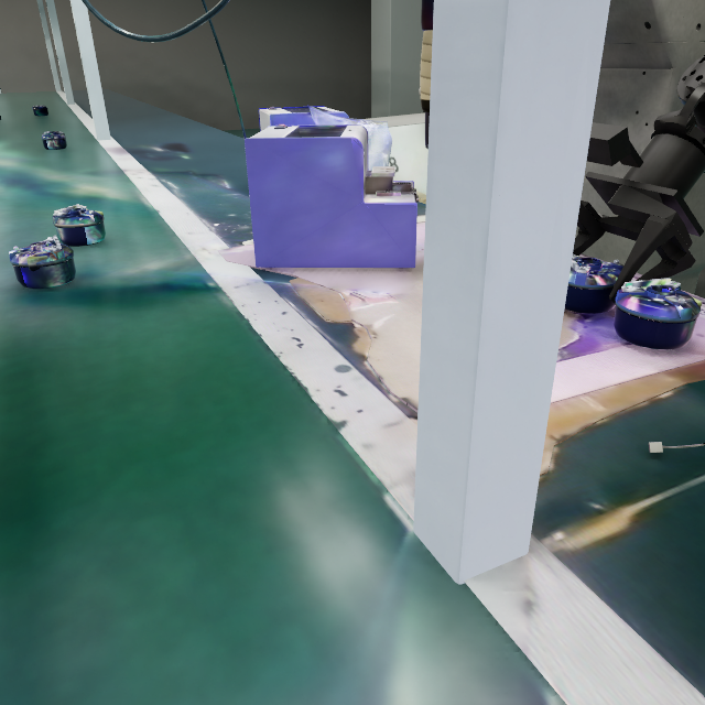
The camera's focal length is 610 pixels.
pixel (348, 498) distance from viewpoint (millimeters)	349
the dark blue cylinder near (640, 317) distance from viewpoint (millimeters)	502
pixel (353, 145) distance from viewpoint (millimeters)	650
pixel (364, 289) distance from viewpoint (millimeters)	654
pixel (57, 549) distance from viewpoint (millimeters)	317
